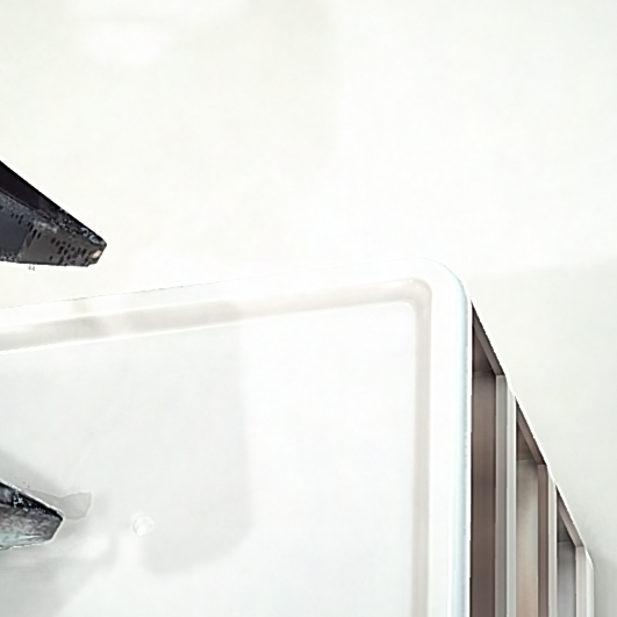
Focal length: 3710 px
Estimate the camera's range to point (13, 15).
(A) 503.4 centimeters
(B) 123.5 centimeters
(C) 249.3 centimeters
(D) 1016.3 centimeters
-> B
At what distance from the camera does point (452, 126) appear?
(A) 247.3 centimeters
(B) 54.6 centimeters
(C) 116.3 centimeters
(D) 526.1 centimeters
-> C
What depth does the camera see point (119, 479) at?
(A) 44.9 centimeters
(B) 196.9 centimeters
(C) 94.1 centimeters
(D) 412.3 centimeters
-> C
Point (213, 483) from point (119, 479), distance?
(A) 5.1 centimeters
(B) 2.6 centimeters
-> B
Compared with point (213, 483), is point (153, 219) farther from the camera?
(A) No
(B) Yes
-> B
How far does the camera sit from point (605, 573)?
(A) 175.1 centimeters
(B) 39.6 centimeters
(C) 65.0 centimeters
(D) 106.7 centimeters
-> D
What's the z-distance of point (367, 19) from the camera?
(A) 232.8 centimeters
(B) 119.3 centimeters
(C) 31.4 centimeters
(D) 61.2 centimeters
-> B
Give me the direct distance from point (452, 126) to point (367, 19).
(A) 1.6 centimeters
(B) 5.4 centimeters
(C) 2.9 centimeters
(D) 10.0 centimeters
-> B
